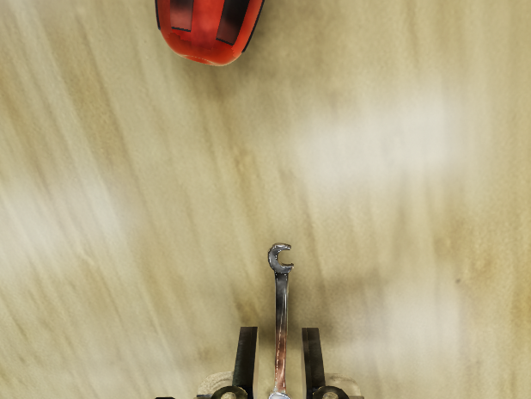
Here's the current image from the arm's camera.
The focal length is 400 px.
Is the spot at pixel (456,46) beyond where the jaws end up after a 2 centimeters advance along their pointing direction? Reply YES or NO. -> NO
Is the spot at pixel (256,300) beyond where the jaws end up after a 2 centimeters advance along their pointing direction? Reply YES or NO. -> NO
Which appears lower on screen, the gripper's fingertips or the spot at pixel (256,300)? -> the gripper's fingertips
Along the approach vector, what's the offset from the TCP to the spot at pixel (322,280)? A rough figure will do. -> ~1 centimeter
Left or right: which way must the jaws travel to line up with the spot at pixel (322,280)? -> right
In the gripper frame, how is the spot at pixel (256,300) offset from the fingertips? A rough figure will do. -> left by 1 centimeter; up by 2 centimeters; forward by 1 centimeter
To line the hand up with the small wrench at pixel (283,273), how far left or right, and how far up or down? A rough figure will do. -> right by 0 centimeters; up by 3 centimeters
